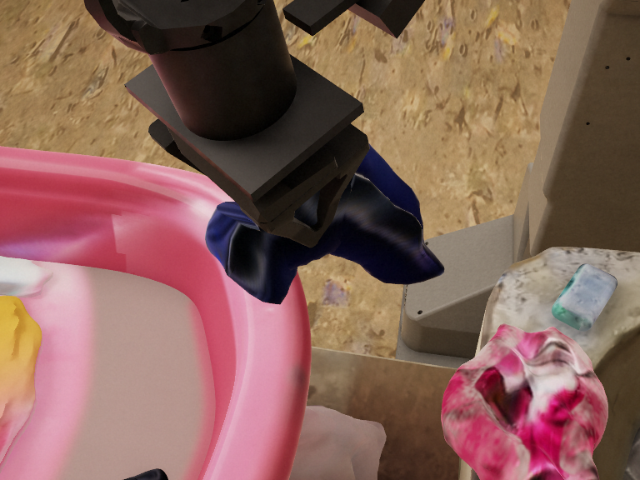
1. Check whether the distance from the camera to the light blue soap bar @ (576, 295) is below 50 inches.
Yes.
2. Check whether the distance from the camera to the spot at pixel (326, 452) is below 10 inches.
No.
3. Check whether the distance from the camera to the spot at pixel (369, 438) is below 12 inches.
No.
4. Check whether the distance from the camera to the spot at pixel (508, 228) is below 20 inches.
No.
